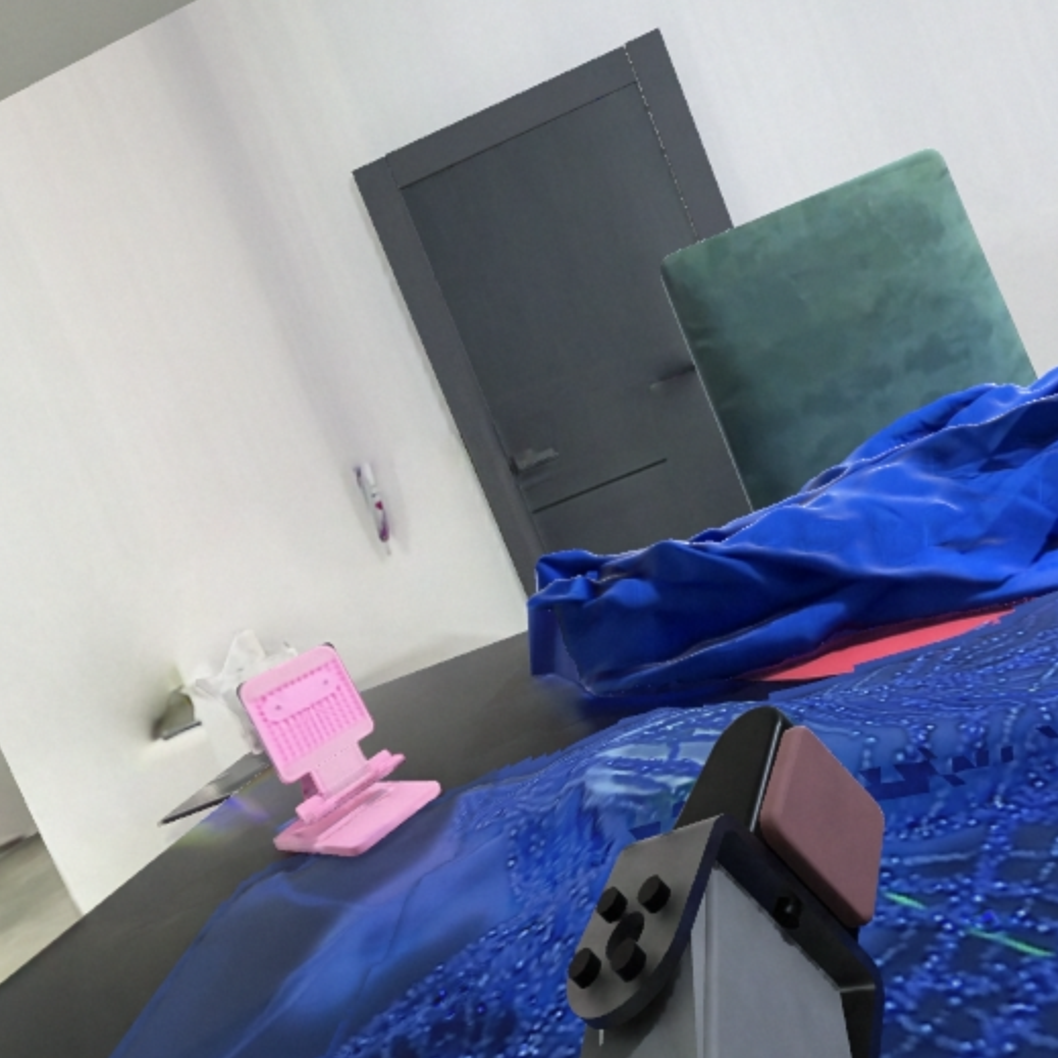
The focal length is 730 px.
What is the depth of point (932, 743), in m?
0.268
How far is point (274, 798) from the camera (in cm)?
62.6
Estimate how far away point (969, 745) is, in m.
0.267
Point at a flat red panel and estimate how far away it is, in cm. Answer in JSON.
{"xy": [842, 649], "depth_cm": 45.2}
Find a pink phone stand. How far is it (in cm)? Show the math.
Location: (296, 706)
Endpoints: (253, 677), (376, 841)
Size in pixels = √((376 - 253)² + (841 - 677)²) = 205 px
True size ≈ 13.2 cm
Distance from the camera = focal length × true size / size in pixels = 730 × 13.2 / 205 = 47.0 cm
